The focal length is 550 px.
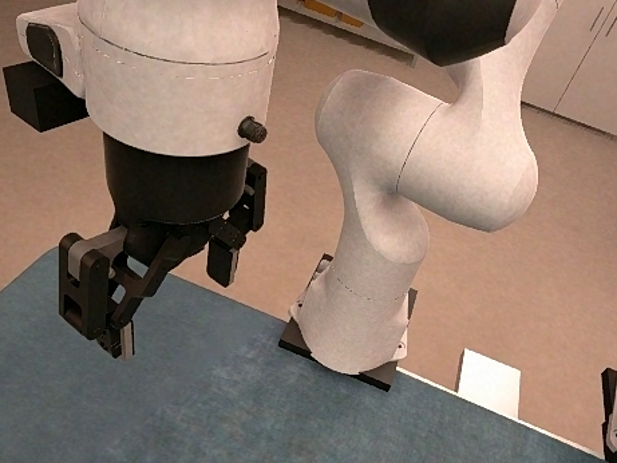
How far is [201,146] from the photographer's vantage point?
0.831ft

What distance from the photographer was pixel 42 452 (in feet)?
2.033

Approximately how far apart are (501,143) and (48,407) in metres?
0.592

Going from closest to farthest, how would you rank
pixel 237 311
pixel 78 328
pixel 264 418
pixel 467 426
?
pixel 78 328, pixel 264 418, pixel 467 426, pixel 237 311

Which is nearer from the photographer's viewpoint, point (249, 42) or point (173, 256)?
point (249, 42)

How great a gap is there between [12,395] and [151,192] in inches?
20.45

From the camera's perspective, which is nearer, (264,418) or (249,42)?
(249,42)

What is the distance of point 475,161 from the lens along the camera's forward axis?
1.743 feet

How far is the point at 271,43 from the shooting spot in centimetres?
24.8

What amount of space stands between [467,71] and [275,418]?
1.566 ft

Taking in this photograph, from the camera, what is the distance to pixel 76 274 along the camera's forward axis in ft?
0.936

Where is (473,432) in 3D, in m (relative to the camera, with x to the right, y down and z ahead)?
(0.229, 0.280, 0.745)

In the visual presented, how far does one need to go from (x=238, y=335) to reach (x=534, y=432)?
1.468 ft

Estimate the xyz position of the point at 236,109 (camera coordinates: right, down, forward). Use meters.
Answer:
(-0.032, -0.055, 0.250)

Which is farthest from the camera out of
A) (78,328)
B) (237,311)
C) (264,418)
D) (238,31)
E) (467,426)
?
(237,311)

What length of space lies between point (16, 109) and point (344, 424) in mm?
565

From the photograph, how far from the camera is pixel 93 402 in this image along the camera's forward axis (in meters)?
0.675

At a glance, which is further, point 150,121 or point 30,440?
point 30,440

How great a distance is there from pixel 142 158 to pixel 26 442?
1.676 ft

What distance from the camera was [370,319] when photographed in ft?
2.321

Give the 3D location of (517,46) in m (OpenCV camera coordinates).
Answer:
(0.211, -0.187, 0.547)

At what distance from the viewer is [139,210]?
285 millimetres

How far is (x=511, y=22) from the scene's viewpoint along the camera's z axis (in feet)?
0.770
